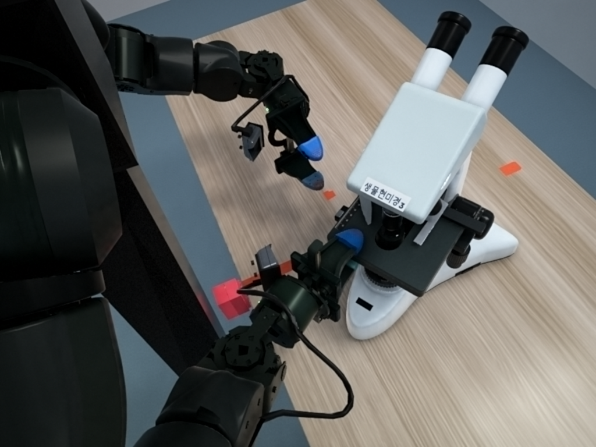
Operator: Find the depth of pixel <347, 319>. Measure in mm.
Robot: 618
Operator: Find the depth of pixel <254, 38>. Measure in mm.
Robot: 1054
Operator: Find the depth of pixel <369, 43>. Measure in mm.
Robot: 990
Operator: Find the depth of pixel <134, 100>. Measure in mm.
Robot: 2136
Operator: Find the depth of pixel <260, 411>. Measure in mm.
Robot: 371
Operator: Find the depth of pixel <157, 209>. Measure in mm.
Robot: 496
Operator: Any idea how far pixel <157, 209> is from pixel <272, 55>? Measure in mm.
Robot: 326
